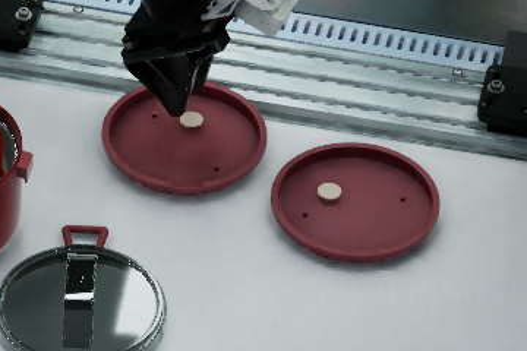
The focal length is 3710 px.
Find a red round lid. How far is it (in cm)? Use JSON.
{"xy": [217, 158], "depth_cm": 327.5}
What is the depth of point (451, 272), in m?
3.17
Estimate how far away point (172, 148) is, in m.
3.28
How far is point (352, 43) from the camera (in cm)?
339.7
